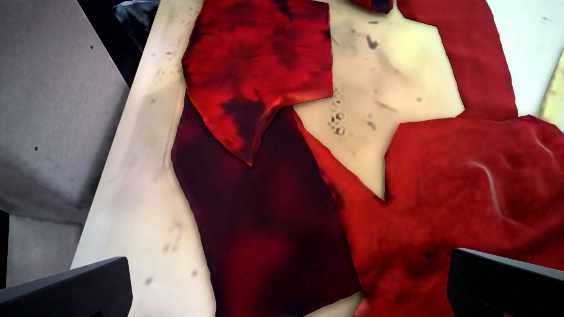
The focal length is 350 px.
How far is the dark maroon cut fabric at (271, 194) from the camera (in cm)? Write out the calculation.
True span ≈ 15.4 cm
Edges: (194, 216), (323, 180)
Span in the image = sqrt((323 - 194)^2 + (216 - 180)^2) = 134 px
Distance = focal length * true span / span in the image = 350 * 15.4 / 134 = 40.2 cm
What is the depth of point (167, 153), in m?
0.429
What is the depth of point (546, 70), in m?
0.496
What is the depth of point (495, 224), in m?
0.365
